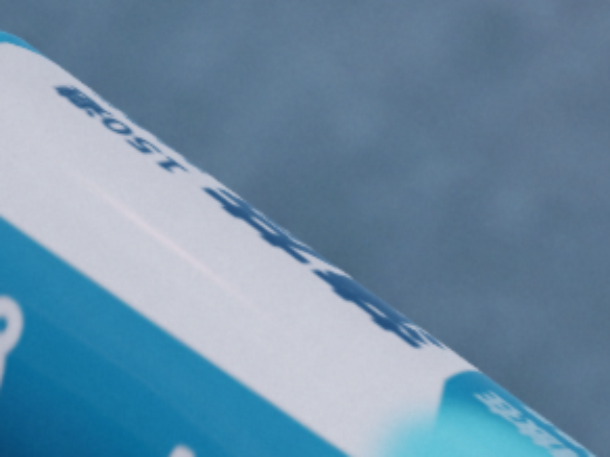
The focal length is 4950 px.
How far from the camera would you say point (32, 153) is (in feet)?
1.75

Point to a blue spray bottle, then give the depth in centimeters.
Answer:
(331, 414), 51.5 centimeters

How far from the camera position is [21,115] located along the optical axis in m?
0.54

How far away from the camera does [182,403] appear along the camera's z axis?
51.9 cm

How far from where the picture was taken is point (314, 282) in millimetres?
529

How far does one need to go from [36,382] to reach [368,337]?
0.04 metres

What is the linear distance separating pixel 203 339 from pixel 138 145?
0.03 meters

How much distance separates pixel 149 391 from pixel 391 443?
2.7 cm

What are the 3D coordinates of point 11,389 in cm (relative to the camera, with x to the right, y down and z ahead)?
(-3.1, 1.7, 52.7)

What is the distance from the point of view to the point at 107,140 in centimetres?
53.9

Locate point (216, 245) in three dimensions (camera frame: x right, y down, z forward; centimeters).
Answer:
(-0.9, 0.2, 52.9)

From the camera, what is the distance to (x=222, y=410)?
51.7 centimetres

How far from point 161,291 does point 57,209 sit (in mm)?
15

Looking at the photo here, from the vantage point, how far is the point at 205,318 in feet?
1.71

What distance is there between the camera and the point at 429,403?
20.38 inches
